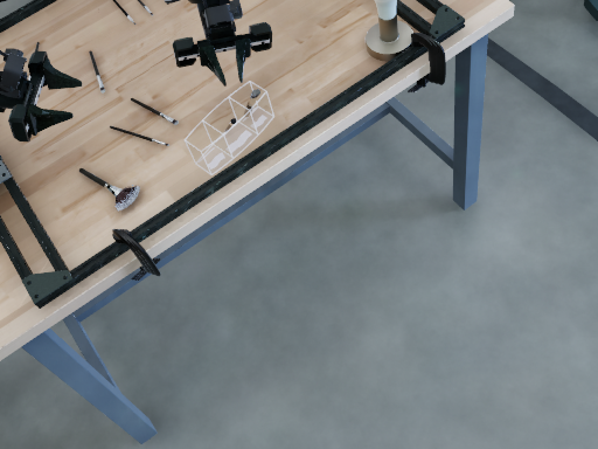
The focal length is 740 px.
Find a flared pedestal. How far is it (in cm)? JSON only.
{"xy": [395, 36], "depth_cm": 148.6}
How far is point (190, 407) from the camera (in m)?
1.973
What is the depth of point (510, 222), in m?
2.107
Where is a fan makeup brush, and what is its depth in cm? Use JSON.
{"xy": [124, 198], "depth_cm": 140.0}
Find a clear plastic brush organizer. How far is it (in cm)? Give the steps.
Pixel: (204, 139)
Endpoints: (195, 162), (266, 91)
Apparent span = sqrt((266 - 195)^2 + (162 - 91)^2) = 100 px
Actual span ≈ 19.3 cm
Distance from the camera = focal length * actual span / apparent span = 740 * 19.3 / 100 = 142.8 cm
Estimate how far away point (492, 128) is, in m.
2.292
